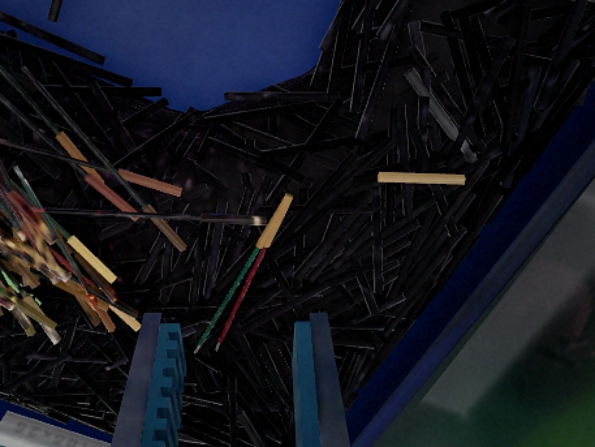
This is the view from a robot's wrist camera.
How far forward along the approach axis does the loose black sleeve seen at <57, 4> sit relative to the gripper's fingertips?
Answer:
62 millimeters.
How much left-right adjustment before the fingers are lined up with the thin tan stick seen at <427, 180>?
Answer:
Right by 43 millimeters.
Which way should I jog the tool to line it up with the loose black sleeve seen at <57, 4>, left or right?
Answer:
Left.
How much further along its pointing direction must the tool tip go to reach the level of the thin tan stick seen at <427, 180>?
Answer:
31 millimeters.
